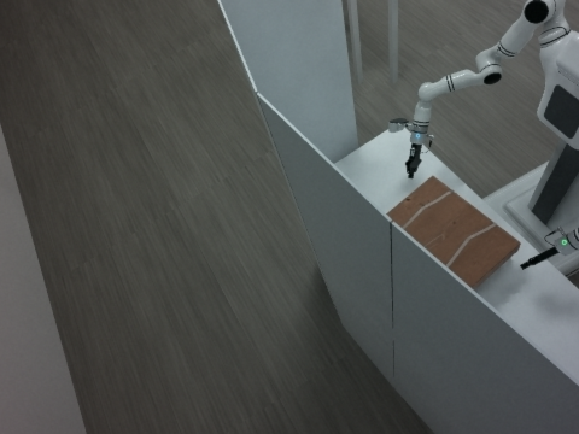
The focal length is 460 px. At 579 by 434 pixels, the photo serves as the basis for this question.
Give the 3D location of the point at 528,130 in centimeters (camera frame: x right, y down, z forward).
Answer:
(142.8, -51.5, 278.7)

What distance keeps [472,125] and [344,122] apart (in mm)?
1317

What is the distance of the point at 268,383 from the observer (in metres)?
2.384

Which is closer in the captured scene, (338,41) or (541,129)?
(338,41)

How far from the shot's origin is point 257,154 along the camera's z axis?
10.220ft

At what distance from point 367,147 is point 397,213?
0.460 metres

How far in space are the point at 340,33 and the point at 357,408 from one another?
170.5 cm

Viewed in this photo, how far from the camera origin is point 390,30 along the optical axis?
2808mm

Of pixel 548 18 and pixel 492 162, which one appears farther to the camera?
pixel 492 162

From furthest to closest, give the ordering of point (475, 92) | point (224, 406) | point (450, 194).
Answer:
1. point (475, 92)
2. point (224, 406)
3. point (450, 194)

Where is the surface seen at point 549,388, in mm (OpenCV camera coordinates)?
(373, 247, 671)

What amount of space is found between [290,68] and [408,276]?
2.993 ft

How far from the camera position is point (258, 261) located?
8.965 feet

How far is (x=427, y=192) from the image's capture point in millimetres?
1735

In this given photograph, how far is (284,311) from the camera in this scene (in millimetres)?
2553

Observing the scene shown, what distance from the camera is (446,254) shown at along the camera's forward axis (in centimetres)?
160.6

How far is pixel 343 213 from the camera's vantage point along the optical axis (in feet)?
3.163

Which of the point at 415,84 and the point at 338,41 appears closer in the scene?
the point at 338,41

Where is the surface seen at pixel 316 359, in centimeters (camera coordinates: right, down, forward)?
(14.0, 74.3, 239.4)

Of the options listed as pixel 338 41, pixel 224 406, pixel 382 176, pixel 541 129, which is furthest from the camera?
pixel 541 129

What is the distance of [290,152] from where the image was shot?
101.6cm

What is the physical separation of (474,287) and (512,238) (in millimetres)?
215

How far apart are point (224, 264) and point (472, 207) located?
154.9 centimetres
